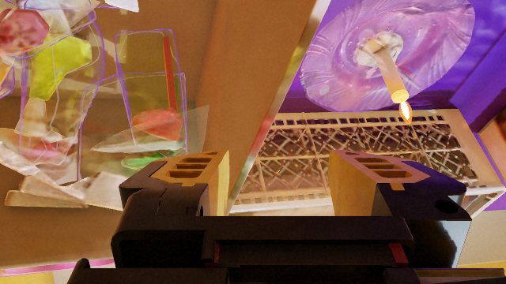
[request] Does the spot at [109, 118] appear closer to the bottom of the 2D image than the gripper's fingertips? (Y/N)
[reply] N.
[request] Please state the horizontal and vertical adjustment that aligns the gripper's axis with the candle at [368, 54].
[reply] 11.9 cm to the right; 5.3 cm down.
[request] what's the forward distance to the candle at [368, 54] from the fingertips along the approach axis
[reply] 30.7 cm.
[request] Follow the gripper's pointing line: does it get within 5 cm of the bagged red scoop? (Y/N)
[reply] N.
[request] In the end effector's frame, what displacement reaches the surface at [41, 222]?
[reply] 19.7 cm to the left; 14.7 cm down; 13.2 cm forward.
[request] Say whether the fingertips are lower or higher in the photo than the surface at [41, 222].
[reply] Higher.
